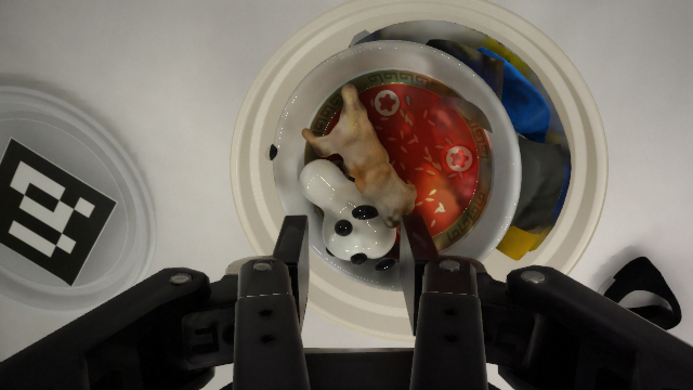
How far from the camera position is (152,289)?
0.126 m

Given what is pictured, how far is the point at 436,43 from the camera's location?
0.613 ft

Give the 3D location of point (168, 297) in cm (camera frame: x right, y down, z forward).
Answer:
(-3.8, 2.2, 12.3)

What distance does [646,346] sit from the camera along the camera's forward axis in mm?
103

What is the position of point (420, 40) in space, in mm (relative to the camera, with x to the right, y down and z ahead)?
(24, -51, 189)

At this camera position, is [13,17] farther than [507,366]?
Yes

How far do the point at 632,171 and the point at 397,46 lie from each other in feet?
0.415

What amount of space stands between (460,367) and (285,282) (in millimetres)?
50

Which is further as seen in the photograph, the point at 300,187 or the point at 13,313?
the point at 13,313

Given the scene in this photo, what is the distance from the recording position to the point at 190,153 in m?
0.261

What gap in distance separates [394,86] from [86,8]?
0.467 feet

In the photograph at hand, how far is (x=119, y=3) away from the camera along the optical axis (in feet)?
0.784

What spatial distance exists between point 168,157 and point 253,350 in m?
0.186

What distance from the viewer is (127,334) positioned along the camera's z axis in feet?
0.368

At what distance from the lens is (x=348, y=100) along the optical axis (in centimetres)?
19.1

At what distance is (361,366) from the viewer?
103mm

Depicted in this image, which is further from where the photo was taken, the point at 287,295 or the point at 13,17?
the point at 13,17
